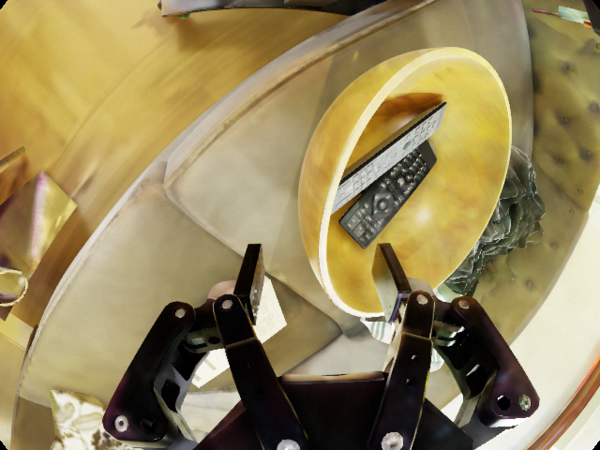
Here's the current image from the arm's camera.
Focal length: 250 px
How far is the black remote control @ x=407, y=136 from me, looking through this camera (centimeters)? about 23.6 centimeters
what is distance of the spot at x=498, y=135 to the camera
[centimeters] about 22.8 centimeters
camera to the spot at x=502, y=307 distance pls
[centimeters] about 49.0 centimeters
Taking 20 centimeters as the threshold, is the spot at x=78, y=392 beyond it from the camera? yes
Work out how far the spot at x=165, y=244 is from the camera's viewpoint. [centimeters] about 28.5 centimeters
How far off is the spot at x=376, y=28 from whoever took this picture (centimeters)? about 23.6 centimeters
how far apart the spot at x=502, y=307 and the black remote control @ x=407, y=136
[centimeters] about 57.2 centimeters
